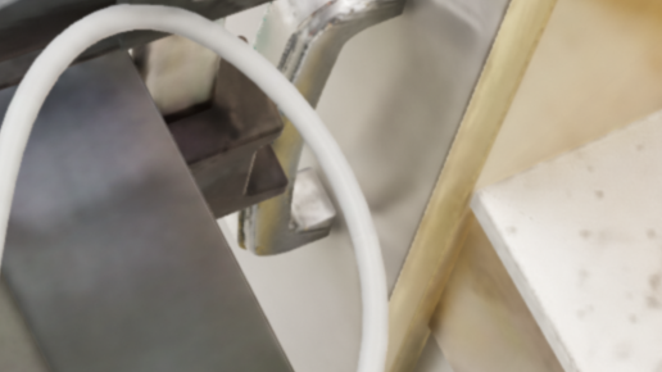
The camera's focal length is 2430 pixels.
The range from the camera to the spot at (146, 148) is forty-three centimetres.
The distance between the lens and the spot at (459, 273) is sixty-seven centimetres.
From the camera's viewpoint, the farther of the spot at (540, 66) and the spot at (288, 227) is the spot at (288, 227).
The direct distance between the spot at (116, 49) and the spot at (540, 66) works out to seventeen centimetres.
